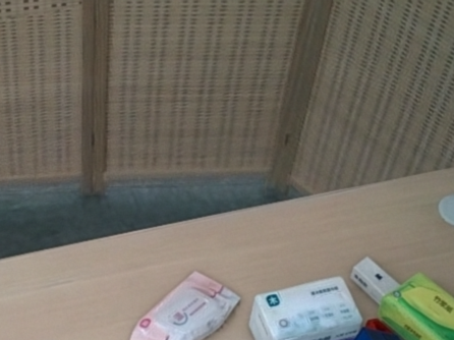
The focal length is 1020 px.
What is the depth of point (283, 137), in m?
2.614
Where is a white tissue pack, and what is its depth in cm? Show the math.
Position in the image: (334, 313)
Opposite edges: (250, 327), (355, 304)
Size in the image = √((355 - 250)² + (327 - 304)²) = 107 px
Actual size ≈ 16.5 cm
Distance from the camera = focal length · actual size / size in the image = 1020 · 16.5 / 107 = 157.3 cm
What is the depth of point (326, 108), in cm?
243.9
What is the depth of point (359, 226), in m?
1.744
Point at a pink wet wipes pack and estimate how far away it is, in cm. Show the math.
Position in the image: (168, 327)
Opposite edges: (164, 297), (203, 338)
Size in the image = √((203 - 164)² + (338 - 297)²) = 57 px
Actual size ≈ 9.2 cm
Distance from the camera = focal length · actual size / size in the image = 1020 · 9.2 / 57 = 164.6 cm
